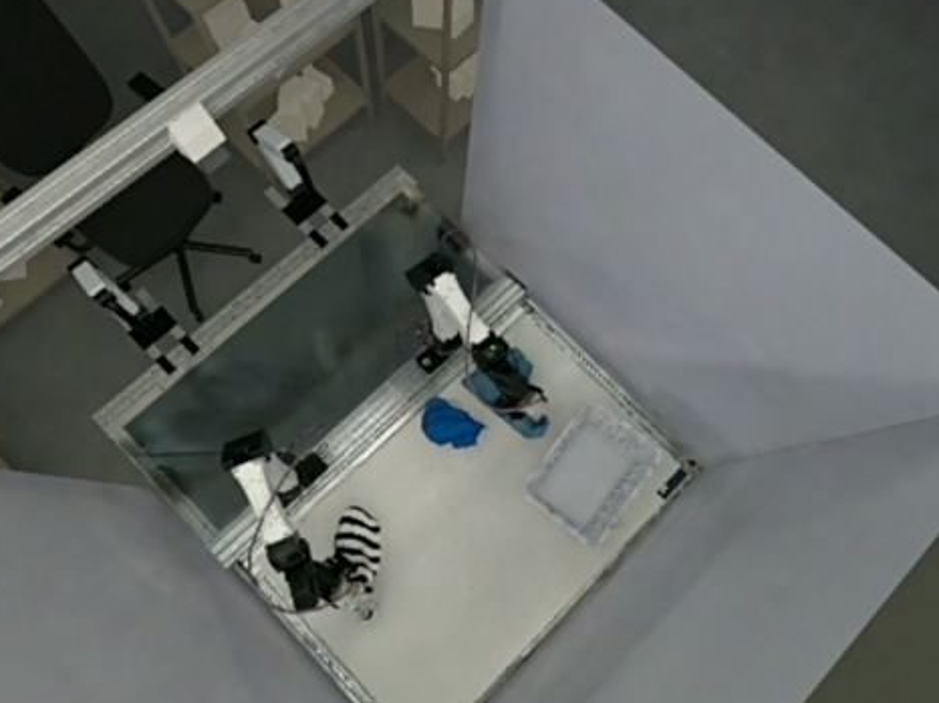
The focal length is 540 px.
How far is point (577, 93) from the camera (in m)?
1.01
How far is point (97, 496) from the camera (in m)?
1.23
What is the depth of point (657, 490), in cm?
163.6
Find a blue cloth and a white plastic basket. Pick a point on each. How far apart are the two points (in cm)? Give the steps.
Blue cloth: pixel (452, 428), depth ≈ 153.2 cm
White plastic basket: pixel (565, 492), depth ≈ 161.9 cm
Gap across the image ≈ 38.8 cm
Depth gap = 161.9 - 153.2 = 8.7 cm
Total distance = √(gap across the image² + depth gap²) = √(38.8² + 8.7²) = 39.8 cm
